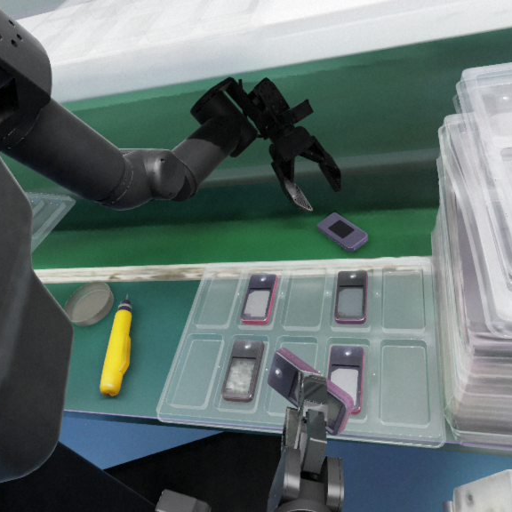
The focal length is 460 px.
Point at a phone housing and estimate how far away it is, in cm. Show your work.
Position in the image: (242, 377)
Edges: (235, 401), (249, 339)
Size in the image = √((249 − 235)² + (401 − 339)²) = 64 px
Real size ≈ 11.0 cm
Depth = focal length × real size / size in the image = 460 × 11.0 / 64 = 79.1 cm
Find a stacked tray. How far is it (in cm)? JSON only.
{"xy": [493, 353], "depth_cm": 45.1}
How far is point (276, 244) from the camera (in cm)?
100.5
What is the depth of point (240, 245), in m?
1.030
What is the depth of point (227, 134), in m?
0.836
